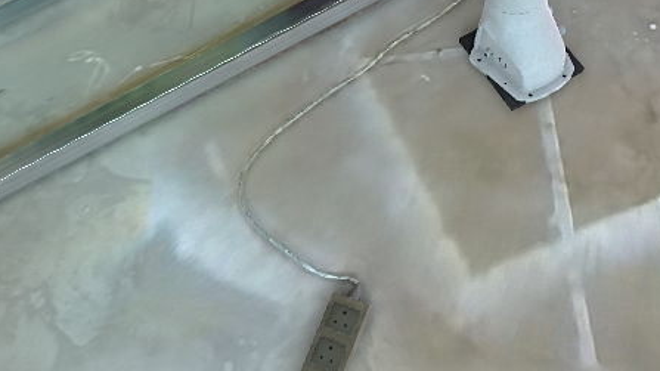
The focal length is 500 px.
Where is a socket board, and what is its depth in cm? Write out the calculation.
Pixel: (318, 364)
Endpoints: (313, 339), (354, 355)
Span in pixels = √((354 - 313)² + (355 - 339)²) = 44 px
Physical span ≈ 7.8 cm
Depth = focal length × physical span / span in pixels = 500 × 7.8 / 44 = 88.6 cm
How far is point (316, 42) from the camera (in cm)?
112.7
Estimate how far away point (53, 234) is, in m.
1.046
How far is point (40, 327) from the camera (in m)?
0.984
